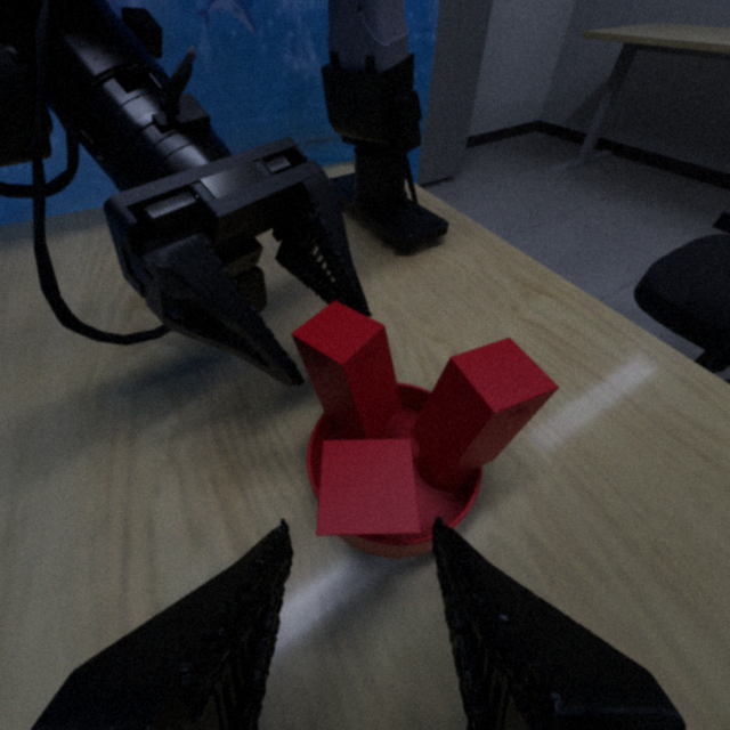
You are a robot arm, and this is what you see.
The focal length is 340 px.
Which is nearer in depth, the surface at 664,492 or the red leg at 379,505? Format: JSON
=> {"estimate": "red leg at 379,505"}
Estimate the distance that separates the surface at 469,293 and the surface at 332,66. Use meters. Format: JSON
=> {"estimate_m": 0.249}
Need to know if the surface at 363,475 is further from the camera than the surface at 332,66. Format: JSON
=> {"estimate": false}
